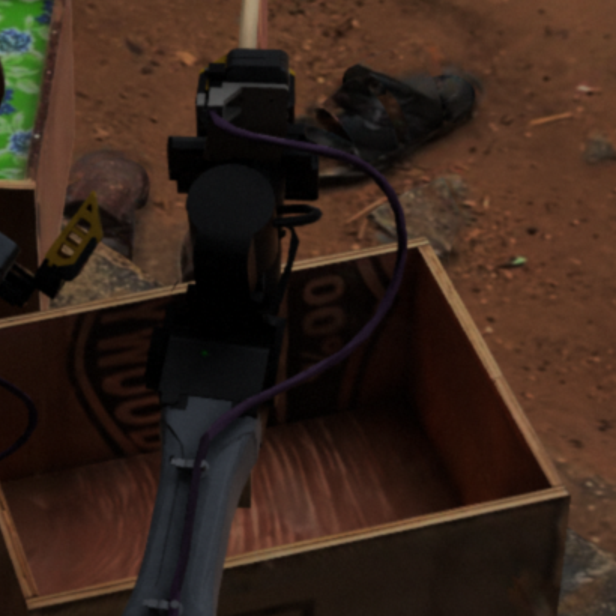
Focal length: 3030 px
### How far from the camera would you say the black sandal at (347, 105) is (meters)? Leave out the unit.
3.43

### How far from the camera would you say the plywood panel at (256, 32) is (meters)? Leave out the unit.
2.07

### How far from the camera would you say the surface at (117, 338) is (meters)? Leave out the unit.
2.53

### How far from the camera would you say the surface at (113, 334) is (meters)? Leave out the unit.
2.53

### How far from the camera would you say the surface at (129, 236) is (meters)? Leave out the unit.
3.16

### How far from the camera would you say the surface at (343, 598) is (meters)? Leave out the unit.
2.36

